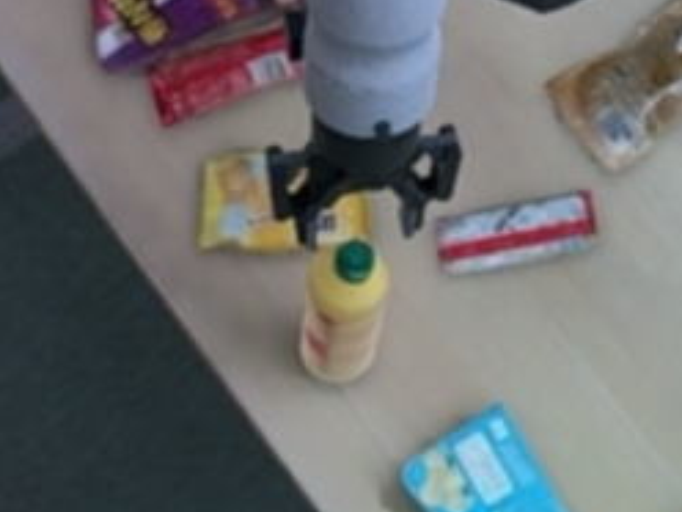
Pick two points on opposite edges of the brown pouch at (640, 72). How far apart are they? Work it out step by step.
True span ≈ 9.2 cm
Edges: (621, 44), (673, 122)
Apparent span = √((673 - 621)² + (122 - 44)²) = 94 px
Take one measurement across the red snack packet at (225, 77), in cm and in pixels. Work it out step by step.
True span ≈ 6.0 cm
Edges: (212, 41), (233, 98)
Apparent span = √((233 - 212)² + (98 - 41)²) = 61 px
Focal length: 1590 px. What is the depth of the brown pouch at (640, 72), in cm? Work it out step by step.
Distance = focal length × true span / apparent span = 1590 × 9.2 / 94 = 155.6 cm
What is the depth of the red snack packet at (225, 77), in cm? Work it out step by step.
Distance = focal length × true span / apparent span = 1590 × 6.0 / 61 = 156.4 cm
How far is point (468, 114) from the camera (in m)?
1.51
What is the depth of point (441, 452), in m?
1.32
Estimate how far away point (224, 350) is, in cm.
138.1
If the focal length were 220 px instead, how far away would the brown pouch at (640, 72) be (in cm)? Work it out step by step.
Distance = focal length × true span / apparent span = 220 × 9.2 / 94 = 21.5 cm
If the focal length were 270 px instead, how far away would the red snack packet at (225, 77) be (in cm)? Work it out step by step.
Distance = focal length × true span / apparent span = 270 × 6.0 / 61 = 26.6 cm
